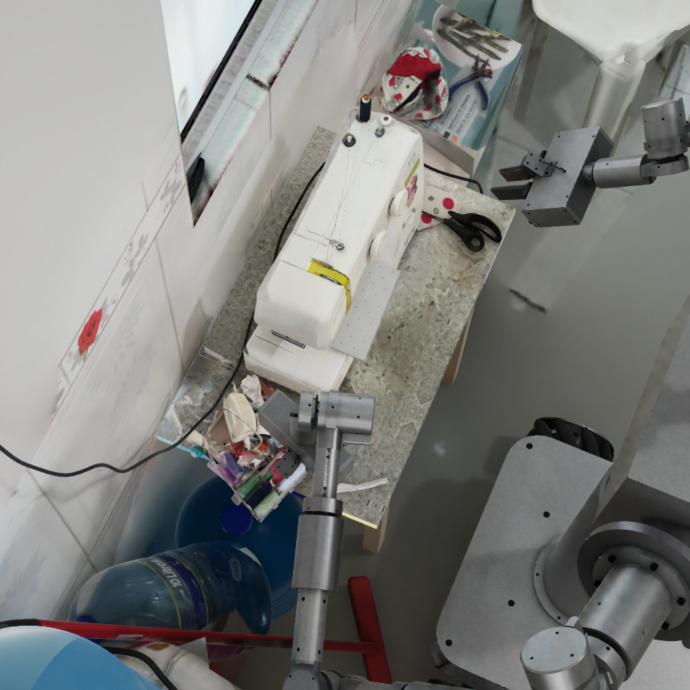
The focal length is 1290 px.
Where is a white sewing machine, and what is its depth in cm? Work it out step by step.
Position in the image: (374, 201)
Endpoints: (277, 383), (403, 123)
Size in the image = sqrt((403 - 277)^2 + (383 - 123)^2) = 289 px
Physical size ≈ 44.6 cm
Distance from the camera = focal length * physical size / size in the image = 1290 * 44.6 / 289 = 199.1 cm
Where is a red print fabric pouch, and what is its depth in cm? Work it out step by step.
Position in the image: (401, 95)
Endpoints: (414, 39), (414, 119)
Size in the image = 119 - 39 = 80 px
Physical size ≈ 16.2 cm
Distance from the camera = focal length * physical size / size in the image = 1290 * 16.2 / 80 = 261.2 cm
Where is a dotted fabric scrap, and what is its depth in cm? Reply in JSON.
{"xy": [443, 200], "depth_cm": 220.7}
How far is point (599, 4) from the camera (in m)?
2.689
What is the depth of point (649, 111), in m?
1.765
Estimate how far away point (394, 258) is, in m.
2.097
